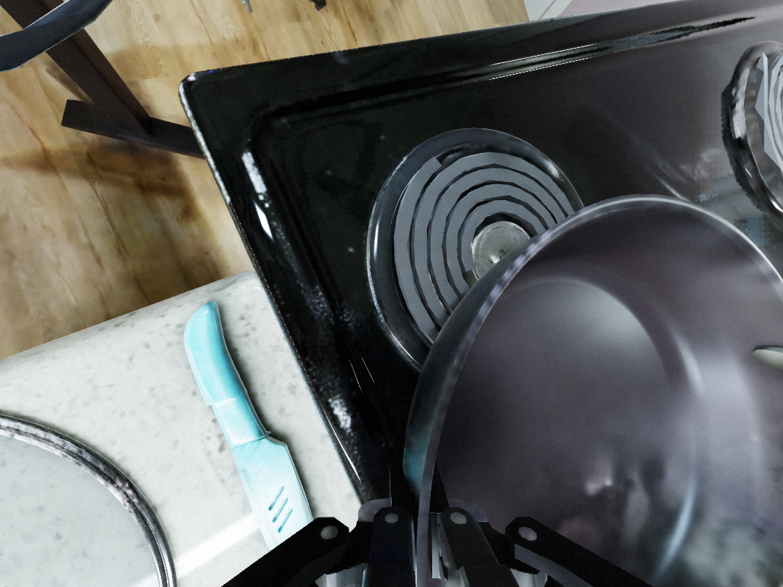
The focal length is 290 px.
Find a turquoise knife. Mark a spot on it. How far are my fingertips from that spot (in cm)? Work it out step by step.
Where the fingertips would meet: at (412, 481), depth ≈ 13.4 cm
Turquoise knife: at (206, 356), depth ≈ 17.8 cm
Ahead = object depth − fingertip depth = 17.8 − 13.4 = 4.4 cm
Right of the fingertips ≈ -12.1 cm
Down from the fingertips ≈ -4.6 cm
Total distance = √(ahead² + right² + down²) = √(4.4² + (-12.1)² + (-4.6)²) = 13.7 cm
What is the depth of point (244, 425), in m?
0.18
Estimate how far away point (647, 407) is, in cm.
21.6
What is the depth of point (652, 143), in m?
0.27
